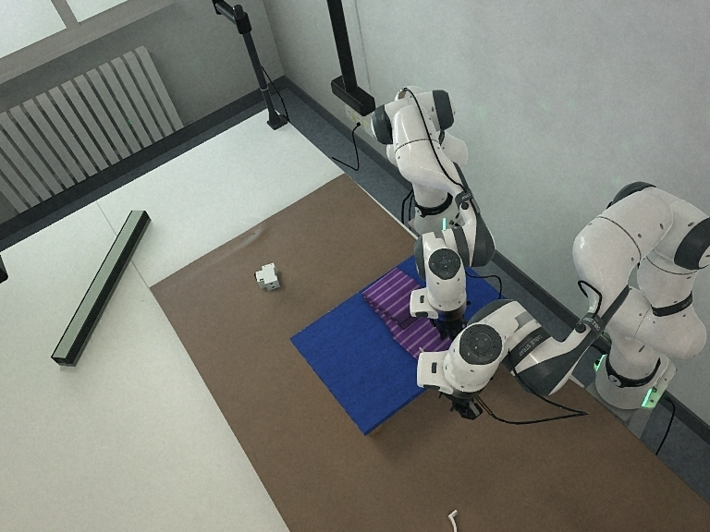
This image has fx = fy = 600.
Prompt: Between the white circuit breaker at <263, 279> and the board at <389, 372>, what's closest to the camera? Answer in a sentence.
Response: The board is in front.

Prompt: Which of the two, pixel <335, 285> or pixel <306, 478>, is further from the camera? Answer in a sentence.
Response: My answer is pixel <335, 285>.

Prompt: Report the depth value at pixel <428, 198>. (Unit: meters) Tell me briefly.
Response: Close to 2.0 m.

Prompt: Of pixel <420, 399> and pixel <242, 27>, is the latter farther from the camera?
Response: yes

Prompt: Looking at this photo, what's the depth of pixel <347, 199> (meters)? Answer in a sentence.
Response: The depth is 2.1 m.

Prompt: What's the depth of pixel <338, 220> in this frame (meters)? Answer in a sentence.
Response: It's about 2.1 m away.

